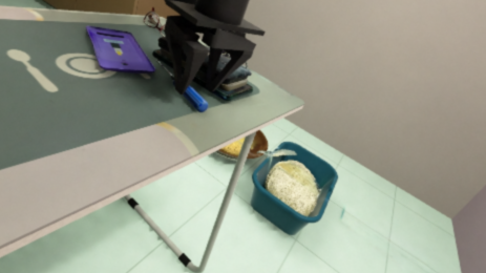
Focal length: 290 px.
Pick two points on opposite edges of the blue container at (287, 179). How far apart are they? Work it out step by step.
Real size ≈ 26.3 cm
Opposite edges: (257, 167), (325, 209)
Size in pixels = √((325 − 257)² + (209 − 167)²) = 80 px
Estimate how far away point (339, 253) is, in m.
0.990
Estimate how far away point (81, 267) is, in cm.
68.2
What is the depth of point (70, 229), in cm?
75.0
